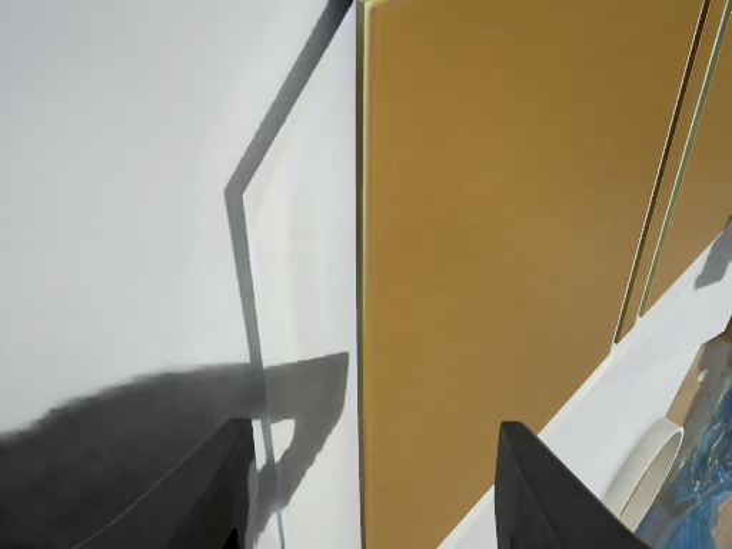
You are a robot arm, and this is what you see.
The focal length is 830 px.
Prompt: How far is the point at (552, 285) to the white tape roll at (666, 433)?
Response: 235 millimeters

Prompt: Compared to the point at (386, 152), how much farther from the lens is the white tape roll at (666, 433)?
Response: About 280 millimeters further away.

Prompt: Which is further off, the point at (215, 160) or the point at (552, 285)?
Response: The point at (552, 285) is further away.

